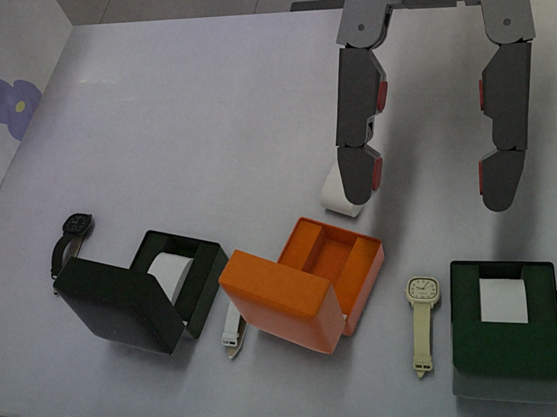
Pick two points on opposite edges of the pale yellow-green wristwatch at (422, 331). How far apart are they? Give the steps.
Real size: about 10.5 cm
Opposite edges: (422, 276), (422, 376)
Apparent size = 376 - 276 = 100 px
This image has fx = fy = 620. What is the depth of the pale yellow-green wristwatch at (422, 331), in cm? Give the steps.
Distance from the camera = focal length * real size / apparent size = 620 * 10.5 / 100 = 65.1 cm
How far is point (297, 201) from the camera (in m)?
0.772
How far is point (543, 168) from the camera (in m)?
0.720
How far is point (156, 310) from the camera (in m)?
0.603
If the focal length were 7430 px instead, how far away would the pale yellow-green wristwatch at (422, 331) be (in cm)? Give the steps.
Distance from the camera = focal length * real size / apparent size = 7430 * 10.5 / 100 = 780.1 cm
